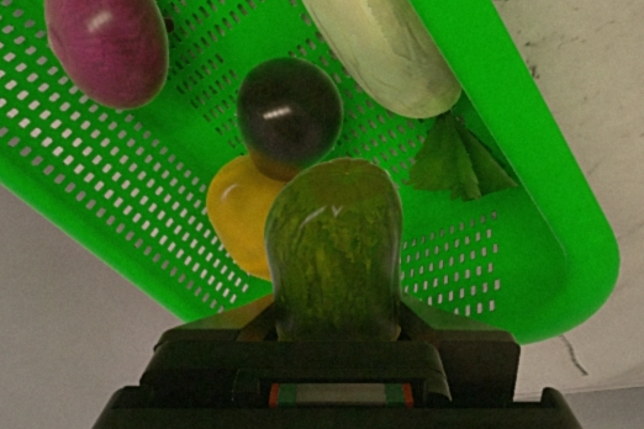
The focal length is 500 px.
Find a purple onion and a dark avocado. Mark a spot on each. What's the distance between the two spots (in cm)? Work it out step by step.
Purple onion: at (128, 42), depth ≈ 23.6 cm
Dark avocado: at (289, 101), depth ≈ 24.4 cm
Difference in the image plane ≈ 7.9 cm
Depth difference = 24.4 − 23.6 = 0.8 cm
Total distance = √(difference in the image plane² + depth difference²) = √(7.9² + 0.8²) = 7.9 cm
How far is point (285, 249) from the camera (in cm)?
14.9
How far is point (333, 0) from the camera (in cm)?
20.5
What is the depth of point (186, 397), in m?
0.116
